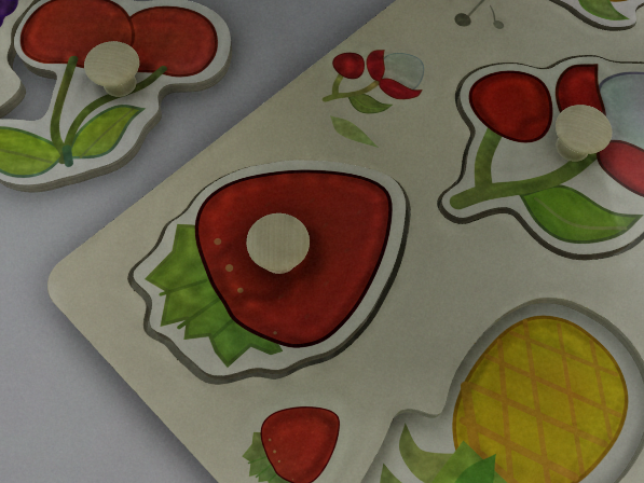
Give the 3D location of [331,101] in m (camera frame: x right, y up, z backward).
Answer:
(0.002, 0.034, -0.169)

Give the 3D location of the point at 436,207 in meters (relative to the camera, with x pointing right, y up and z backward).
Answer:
(0.026, 0.008, -0.157)

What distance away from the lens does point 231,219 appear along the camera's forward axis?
15.4 cm

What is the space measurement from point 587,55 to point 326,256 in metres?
0.089

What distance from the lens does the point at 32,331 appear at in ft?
0.501

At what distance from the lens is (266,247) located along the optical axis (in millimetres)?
141

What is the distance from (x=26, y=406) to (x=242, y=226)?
0.058 meters

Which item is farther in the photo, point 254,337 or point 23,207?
point 23,207

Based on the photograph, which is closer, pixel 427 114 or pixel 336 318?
pixel 336 318

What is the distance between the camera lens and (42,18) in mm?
186

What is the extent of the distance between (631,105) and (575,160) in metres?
0.024

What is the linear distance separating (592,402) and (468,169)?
0.058m

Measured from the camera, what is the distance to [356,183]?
0.159 meters

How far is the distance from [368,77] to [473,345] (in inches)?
2.81

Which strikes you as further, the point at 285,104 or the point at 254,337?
the point at 285,104

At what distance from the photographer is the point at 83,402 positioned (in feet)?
0.479

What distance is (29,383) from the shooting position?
0.485 ft

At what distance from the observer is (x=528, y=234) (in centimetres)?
15.5

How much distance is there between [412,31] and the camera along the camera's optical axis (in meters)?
0.179

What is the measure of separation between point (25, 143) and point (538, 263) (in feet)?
0.406

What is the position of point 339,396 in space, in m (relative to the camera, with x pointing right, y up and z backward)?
(0.004, -0.031, -0.138)
